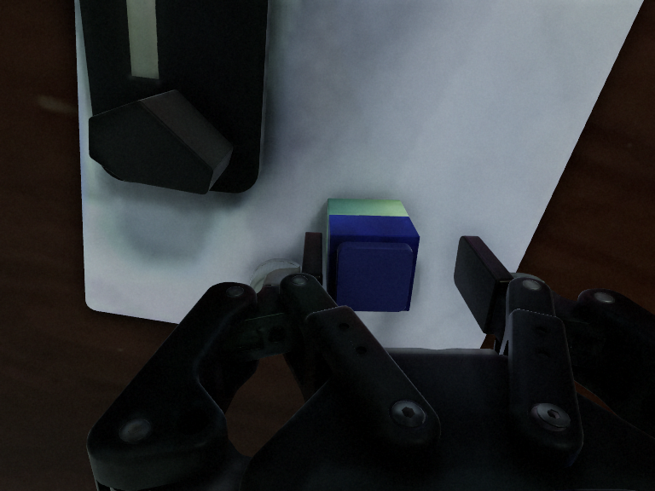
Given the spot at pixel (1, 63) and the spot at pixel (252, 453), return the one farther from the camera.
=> The spot at pixel (252, 453).
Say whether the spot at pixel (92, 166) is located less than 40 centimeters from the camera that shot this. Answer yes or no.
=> Yes.
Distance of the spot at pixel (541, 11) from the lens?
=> Around 15.1 centimeters.
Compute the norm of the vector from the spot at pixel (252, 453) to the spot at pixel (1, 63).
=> Around 23.8 centimeters.
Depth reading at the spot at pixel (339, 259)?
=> Around 14.4 centimeters.
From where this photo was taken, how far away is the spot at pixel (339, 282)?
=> Around 14.8 centimeters.
